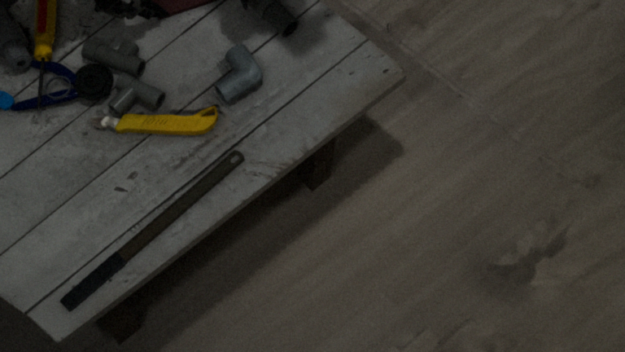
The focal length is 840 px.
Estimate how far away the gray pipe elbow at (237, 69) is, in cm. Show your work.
Physical span ≈ 5.9 cm
Edge pixels: (214, 86), (254, 59)
Apparent span = sqrt((254 - 214)^2 + (86 - 59)^2) = 48 px
Distance from the camera = focal length * physical span / apparent span = 840 * 5.9 / 48 = 103.2 cm
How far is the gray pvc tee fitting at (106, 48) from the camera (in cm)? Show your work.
Physical span ≈ 7.6 cm
Edge pixels: (85, 41), (145, 63)
Apparent span = sqrt((145 - 85)^2 + (63 - 41)^2) = 64 px
Distance from the camera = focal length * physical span / apparent span = 840 * 7.6 / 64 = 99.8 cm
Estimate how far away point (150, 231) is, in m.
0.944
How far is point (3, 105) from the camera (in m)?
0.997
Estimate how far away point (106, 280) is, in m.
0.919
